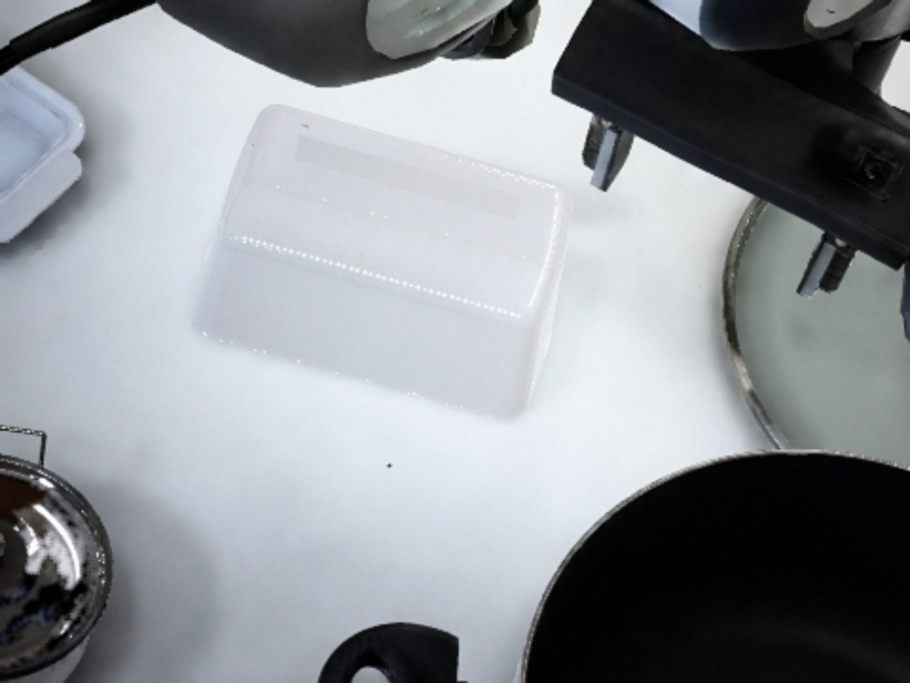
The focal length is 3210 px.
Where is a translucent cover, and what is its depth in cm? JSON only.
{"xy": [321, 277], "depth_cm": 128.0}
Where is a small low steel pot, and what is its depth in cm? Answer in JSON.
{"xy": [48, 668], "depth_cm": 119.3}
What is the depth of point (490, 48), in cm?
73.1
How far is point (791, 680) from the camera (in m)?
1.279
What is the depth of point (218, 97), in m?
1.395
